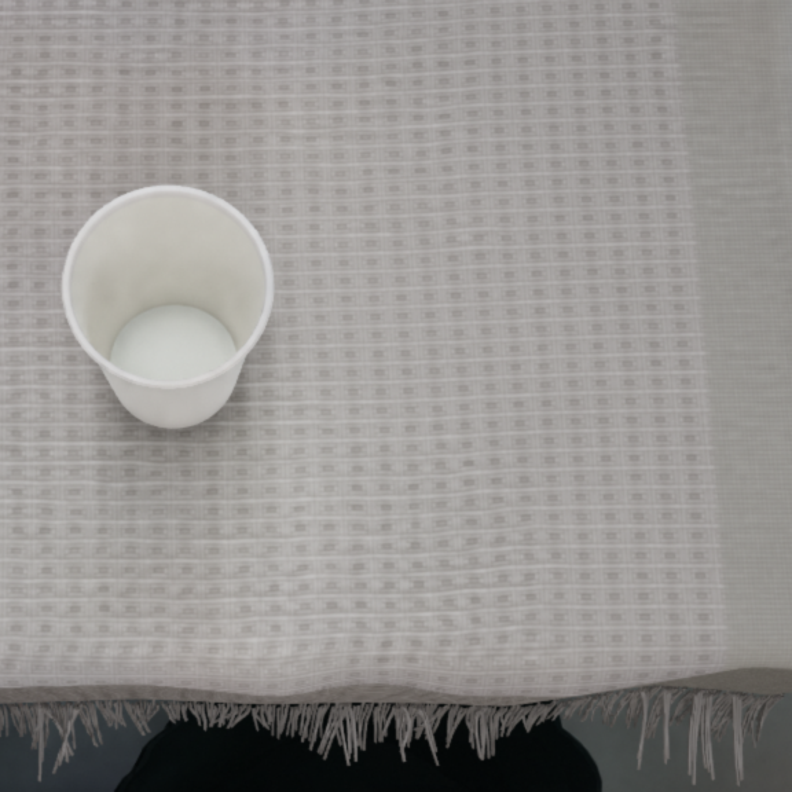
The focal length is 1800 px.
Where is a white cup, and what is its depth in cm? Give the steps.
Position in the image: (179, 267)
Endpoints: (114, 391), (214, 195)
Size in the image = sqrt((214 - 114)^2 + (391 - 195)^2) = 220 px
Physical size ≈ 8.4 cm
Depth = focal length * physical size / size in the image = 1800 * 8.4 / 220 = 68.7 cm
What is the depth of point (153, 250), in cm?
68.1
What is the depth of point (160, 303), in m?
0.727
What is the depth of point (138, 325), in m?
0.727
